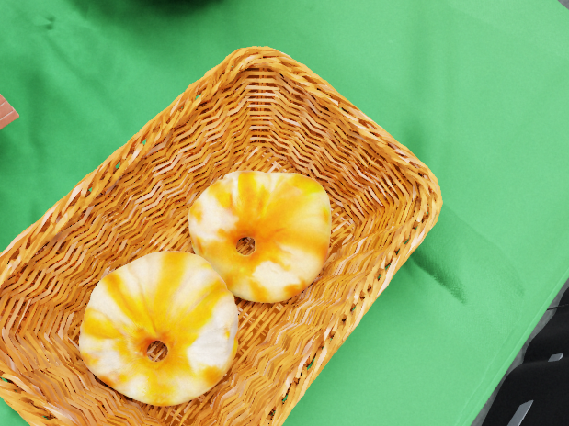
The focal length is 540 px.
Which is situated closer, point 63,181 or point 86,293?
point 86,293

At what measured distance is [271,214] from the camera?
0.40 metres

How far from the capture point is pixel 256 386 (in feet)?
1.19

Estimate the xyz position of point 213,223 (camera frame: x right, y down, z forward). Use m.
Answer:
(-0.052, 0.009, 0.411)

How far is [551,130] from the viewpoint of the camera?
0.53 metres

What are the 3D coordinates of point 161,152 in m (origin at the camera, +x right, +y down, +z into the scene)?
(-0.087, -0.042, 0.394)

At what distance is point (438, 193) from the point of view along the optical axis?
39.2cm

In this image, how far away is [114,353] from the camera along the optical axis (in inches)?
14.52

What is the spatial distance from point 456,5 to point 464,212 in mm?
232

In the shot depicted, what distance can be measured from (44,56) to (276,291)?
0.29m

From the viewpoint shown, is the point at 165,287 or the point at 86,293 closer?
the point at 165,287

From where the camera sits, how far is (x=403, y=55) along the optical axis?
0.54m

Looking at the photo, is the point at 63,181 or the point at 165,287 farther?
the point at 63,181

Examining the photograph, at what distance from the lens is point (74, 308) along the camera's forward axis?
403mm

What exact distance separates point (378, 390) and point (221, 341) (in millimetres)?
139

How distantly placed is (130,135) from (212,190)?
0.350 feet

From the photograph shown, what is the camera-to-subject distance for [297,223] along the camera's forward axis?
0.40 meters

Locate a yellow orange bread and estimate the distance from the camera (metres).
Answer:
(197, 362), 0.369 metres
